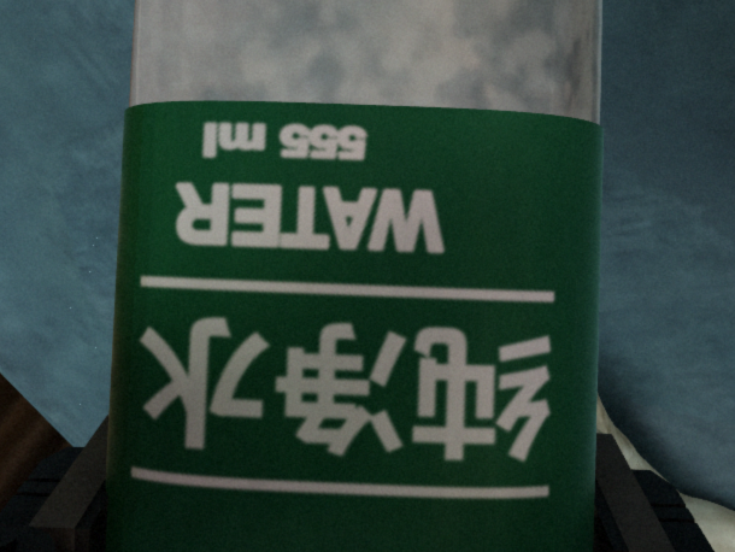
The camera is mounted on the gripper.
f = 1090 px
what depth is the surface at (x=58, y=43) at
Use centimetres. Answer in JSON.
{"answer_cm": 30.1}
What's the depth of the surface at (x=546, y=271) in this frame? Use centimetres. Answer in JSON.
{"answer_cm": 11.8}
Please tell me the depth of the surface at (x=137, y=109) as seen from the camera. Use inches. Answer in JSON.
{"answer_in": 4.8}
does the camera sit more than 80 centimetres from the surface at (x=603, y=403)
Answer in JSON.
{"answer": false}
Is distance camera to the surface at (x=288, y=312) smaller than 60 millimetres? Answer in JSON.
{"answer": false}
